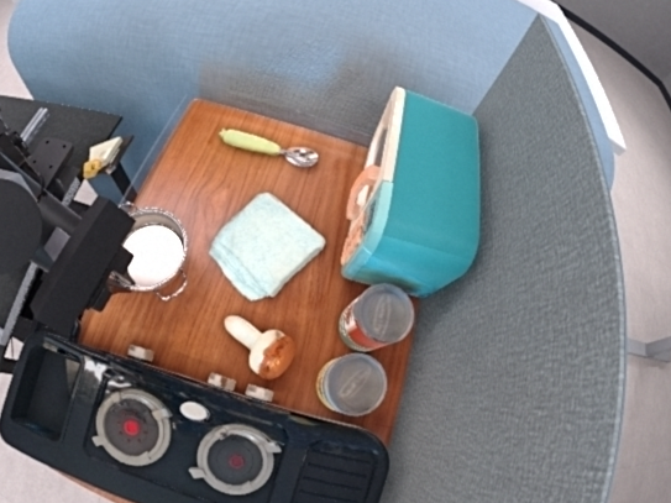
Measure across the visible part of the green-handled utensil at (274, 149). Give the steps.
Real size ≈ 14.8 cm
Edges: (220, 135), (317, 160)
Size in the image = sqrt((317 - 220)^2 + (160 - 135)^2) = 100 px
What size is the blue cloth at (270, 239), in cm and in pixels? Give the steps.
Real size ≈ 12.1 cm
Edges: (230, 279), (296, 215)
Size in the image = sqrt((296 - 230)^2 + (279 - 215)^2) = 92 px
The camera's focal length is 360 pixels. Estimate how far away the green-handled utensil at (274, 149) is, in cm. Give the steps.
Depth = focal length * real size / size in the image = 360 * 14.8 / 100 = 53.3 cm
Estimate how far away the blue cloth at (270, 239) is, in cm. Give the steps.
Depth = focal length * real size / size in the image = 360 * 12.1 / 92 = 47.3 cm
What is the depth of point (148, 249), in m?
0.402
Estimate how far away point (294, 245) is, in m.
0.450
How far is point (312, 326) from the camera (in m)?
0.417
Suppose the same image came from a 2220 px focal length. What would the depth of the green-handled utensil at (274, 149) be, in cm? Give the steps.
Depth = focal length * real size / size in the image = 2220 * 14.8 / 100 = 328.6 cm
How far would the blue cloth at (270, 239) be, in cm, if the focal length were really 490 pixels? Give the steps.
Depth = focal length * real size / size in the image = 490 * 12.1 / 92 = 64.4 cm
